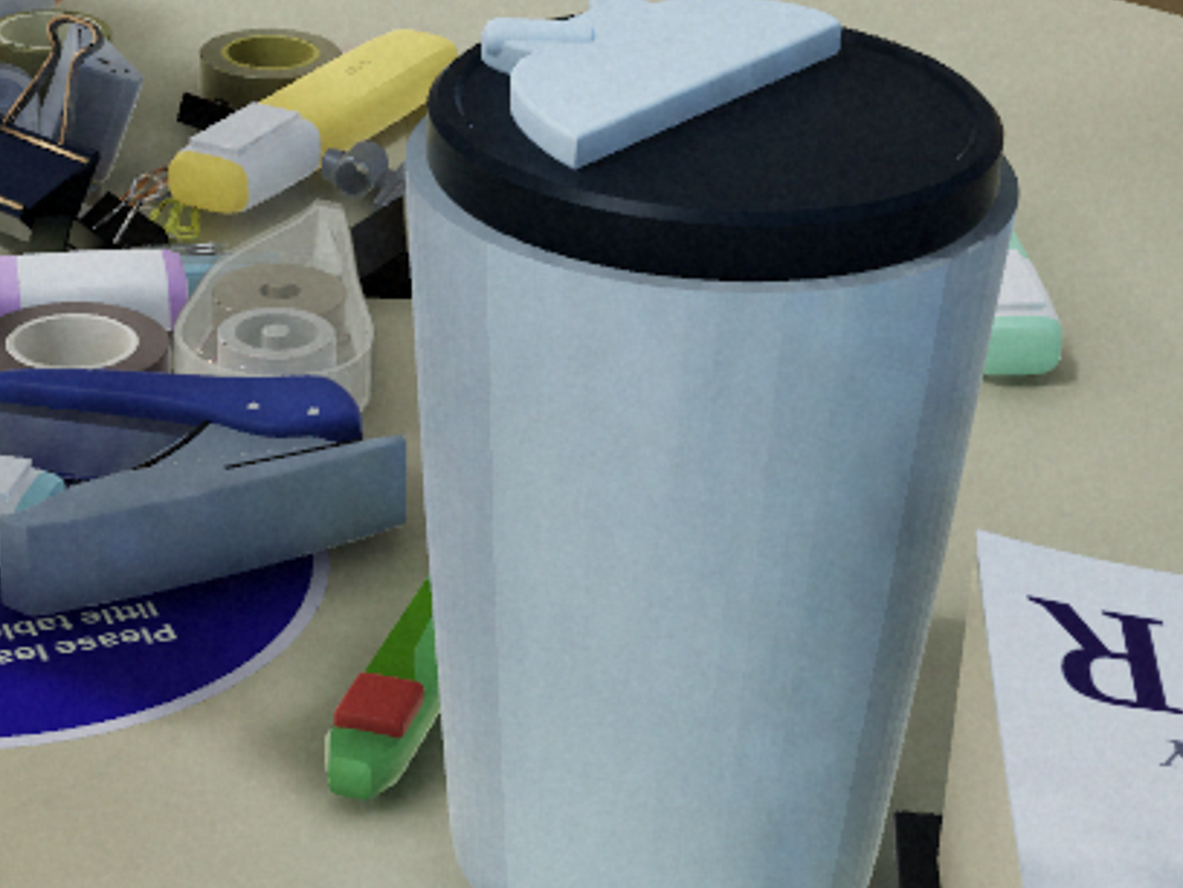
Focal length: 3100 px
| lens-to-tumbler at x=729, y=494 distance | 43.9 cm |
| range to the blue stapler at x=146, y=532 | 58.5 cm |
| the blue stapler at x=146, y=532 - width | 6.9 cm |
